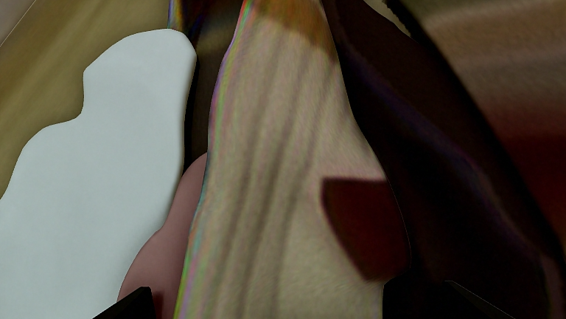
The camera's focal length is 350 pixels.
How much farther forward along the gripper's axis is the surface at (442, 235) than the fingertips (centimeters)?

The surface at (442, 235): 1.8 centimeters.

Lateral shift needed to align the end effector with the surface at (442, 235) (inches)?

Close to 2.0 inches to the right.

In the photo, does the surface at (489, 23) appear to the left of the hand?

No.

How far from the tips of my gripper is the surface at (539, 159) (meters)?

The gap is 0.093 meters.

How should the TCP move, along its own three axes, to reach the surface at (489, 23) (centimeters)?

It's 7.1 centimeters to the right, 7.8 centimeters up and 5.5 centimeters forward in the gripper's frame.

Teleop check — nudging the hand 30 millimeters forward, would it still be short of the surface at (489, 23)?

Yes.

